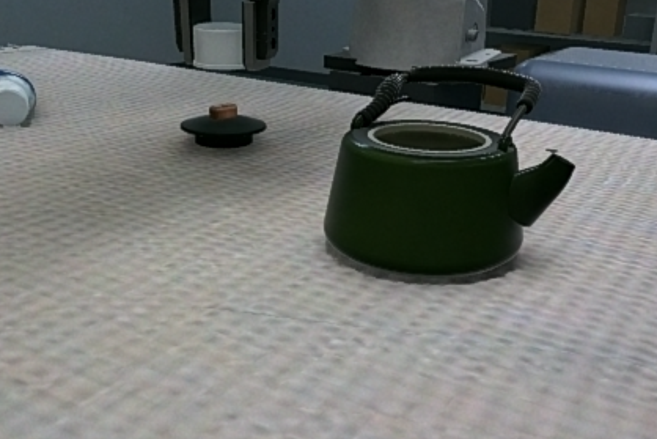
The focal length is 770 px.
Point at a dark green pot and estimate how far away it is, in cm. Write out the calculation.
Pixel: (406, 206)
Endpoints: (339, 148), (557, 196)
Span in pixels = sqrt((557 - 339)^2 + (196 - 148)^2) = 223 px
Actual span ≈ 10.1 cm
Distance = focal length * actual span / span in pixels = 770 * 10.1 / 223 = 34.9 cm
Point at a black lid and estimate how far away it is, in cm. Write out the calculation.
Pixel: (228, 129)
Endpoints: (181, 126), (266, 126)
Span in pixels = 266 - 181 = 85 px
Actual span ≈ 6.0 cm
Distance = focal length * actual span / span in pixels = 770 * 6.0 / 85 = 54.4 cm
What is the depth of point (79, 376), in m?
0.257
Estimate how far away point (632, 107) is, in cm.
79.9
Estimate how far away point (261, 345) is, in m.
0.282
